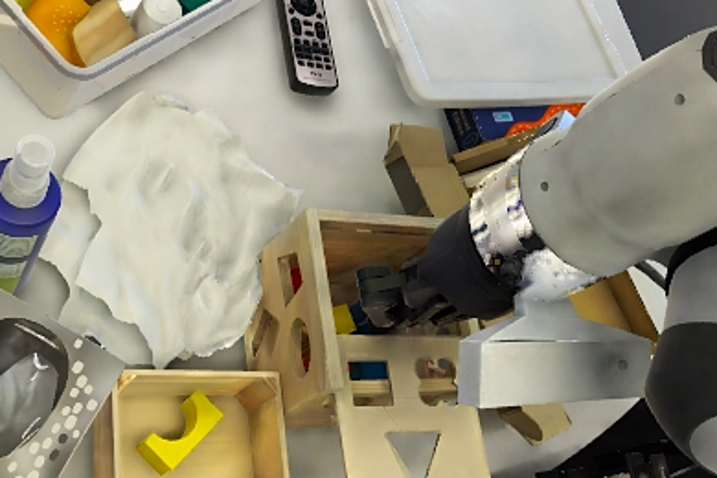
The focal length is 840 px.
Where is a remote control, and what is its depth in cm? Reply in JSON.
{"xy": [307, 61], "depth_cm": 84.6}
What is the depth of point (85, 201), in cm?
70.2
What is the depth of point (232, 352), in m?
0.720
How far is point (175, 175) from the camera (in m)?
0.722
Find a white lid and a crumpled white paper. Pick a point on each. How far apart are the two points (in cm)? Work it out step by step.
White lid: pixel (523, 48), depth ≈ 96.4 cm
Crumpled white paper: pixel (188, 267), depth ≈ 70.8 cm
Offset in the image plane ≈ 42.6 cm
Depth offset = 96.4 − 70.8 = 25.6 cm
Distance = √(offset in the image plane² + depth offset²) = √(42.6² + 25.6²) = 49.7 cm
